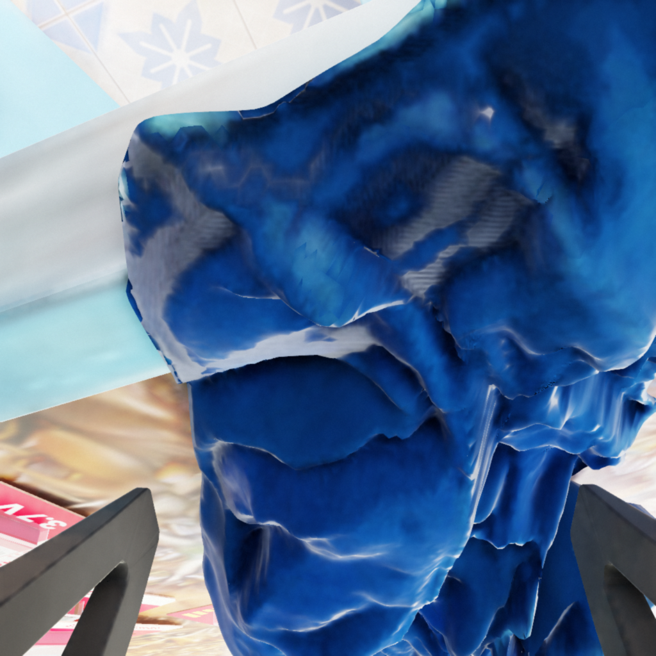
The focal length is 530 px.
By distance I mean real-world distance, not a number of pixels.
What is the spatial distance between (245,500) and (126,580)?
26 mm

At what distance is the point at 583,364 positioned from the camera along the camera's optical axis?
0.086 meters

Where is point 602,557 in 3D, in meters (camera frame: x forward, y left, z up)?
(0.094, -0.049, -0.041)

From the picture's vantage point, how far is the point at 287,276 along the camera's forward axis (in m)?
0.064

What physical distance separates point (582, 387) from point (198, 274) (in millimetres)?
83

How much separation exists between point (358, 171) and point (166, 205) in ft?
0.080

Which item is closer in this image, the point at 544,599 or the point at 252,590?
the point at 252,590

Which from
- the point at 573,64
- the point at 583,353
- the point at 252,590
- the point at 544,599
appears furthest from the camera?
the point at 544,599

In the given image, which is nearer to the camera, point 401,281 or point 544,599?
point 401,281

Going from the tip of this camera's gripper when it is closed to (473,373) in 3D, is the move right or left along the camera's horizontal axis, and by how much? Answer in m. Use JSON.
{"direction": "right", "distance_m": 0.017}

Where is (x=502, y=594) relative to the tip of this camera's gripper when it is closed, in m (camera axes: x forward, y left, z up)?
(0.018, -0.036, -0.027)

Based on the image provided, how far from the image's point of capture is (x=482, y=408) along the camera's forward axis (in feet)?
0.298

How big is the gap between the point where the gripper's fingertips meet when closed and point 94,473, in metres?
0.079

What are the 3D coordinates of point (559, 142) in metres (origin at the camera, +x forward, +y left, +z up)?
(0.060, -0.027, 0.021)

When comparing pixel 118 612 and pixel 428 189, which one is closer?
pixel 428 189

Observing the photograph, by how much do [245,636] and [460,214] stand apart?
0.122m

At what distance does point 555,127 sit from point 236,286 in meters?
0.042

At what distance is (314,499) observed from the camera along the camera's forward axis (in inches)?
3.76

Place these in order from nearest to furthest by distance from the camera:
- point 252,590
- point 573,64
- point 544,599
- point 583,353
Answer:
point 573,64 → point 583,353 → point 252,590 → point 544,599

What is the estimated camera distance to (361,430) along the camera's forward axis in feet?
0.306

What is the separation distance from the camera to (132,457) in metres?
0.141

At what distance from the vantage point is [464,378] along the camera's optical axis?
85 millimetres

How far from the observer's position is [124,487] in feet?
0.508

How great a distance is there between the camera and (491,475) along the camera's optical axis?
0.124m

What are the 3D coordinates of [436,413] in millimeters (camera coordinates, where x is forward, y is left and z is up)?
(94, -19, -15)

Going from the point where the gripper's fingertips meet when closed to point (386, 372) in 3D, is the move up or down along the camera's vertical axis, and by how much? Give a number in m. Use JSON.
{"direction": "up", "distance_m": 0.031}

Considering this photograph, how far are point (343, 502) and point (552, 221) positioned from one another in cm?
5.8
